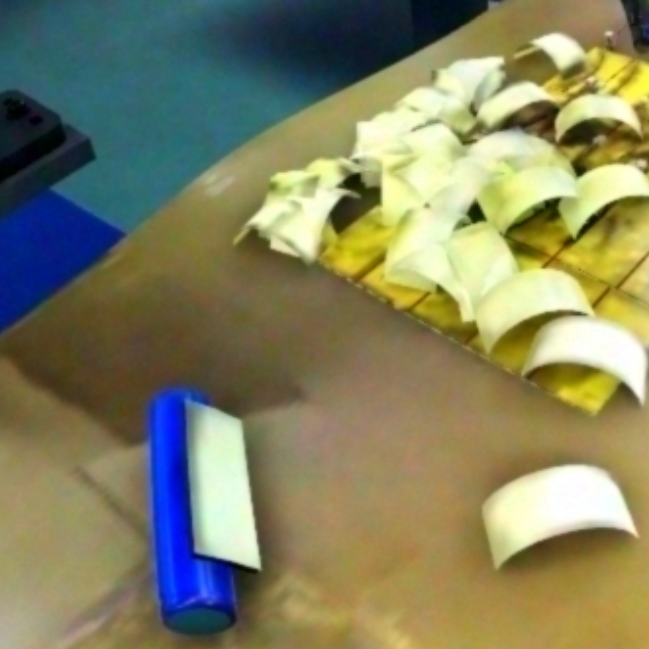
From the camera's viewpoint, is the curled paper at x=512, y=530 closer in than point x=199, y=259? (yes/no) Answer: Yes
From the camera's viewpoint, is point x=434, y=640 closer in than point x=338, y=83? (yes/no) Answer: Yes
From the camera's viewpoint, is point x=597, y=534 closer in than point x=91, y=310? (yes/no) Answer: Yes
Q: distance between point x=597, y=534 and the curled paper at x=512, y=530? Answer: 24 millimetres
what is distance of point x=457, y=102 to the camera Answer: 317 millimetres
